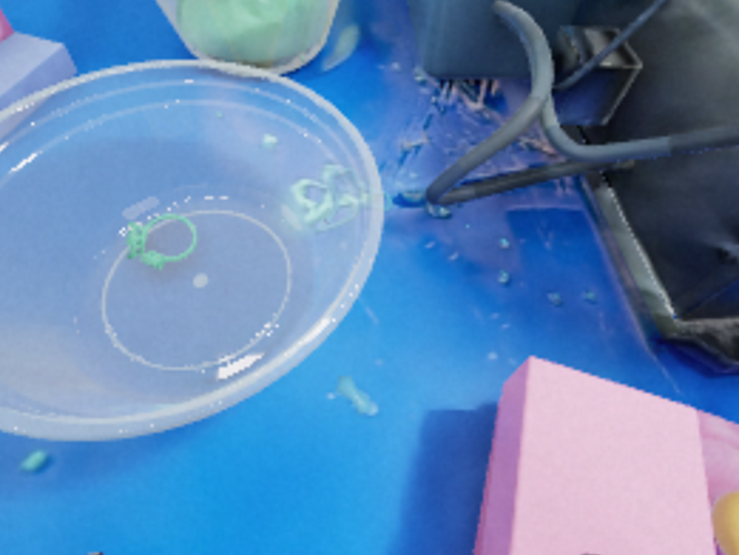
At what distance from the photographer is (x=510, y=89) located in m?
0.269

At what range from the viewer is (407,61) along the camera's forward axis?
10.84 inches

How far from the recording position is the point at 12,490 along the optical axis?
158mm

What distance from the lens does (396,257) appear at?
20.6 cm

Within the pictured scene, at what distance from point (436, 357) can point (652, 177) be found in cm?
11.9

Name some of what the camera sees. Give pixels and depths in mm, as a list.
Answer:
- clear plastic tub [86, 351]: 177 mm

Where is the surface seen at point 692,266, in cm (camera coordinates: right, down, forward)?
(12.5, -0.7, 17.3)

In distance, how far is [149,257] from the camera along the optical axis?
184 mm

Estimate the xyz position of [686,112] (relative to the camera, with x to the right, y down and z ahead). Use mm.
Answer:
(124, -66, 164)

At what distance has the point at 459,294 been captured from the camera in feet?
0.653

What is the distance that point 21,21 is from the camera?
0.876ft

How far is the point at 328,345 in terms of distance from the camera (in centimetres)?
18.5

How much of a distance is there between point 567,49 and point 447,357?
14.5 centimetres
